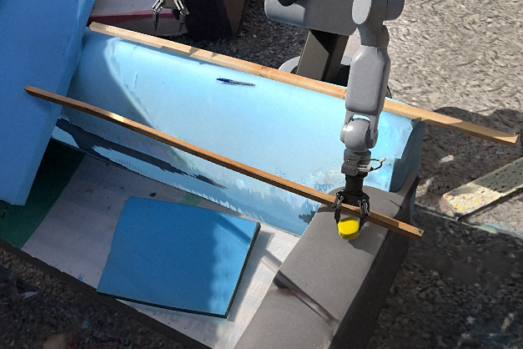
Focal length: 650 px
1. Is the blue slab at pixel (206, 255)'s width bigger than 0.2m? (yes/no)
yes
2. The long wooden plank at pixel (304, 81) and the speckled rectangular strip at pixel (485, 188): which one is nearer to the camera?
long wooden plank
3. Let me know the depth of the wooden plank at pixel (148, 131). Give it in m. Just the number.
2.30
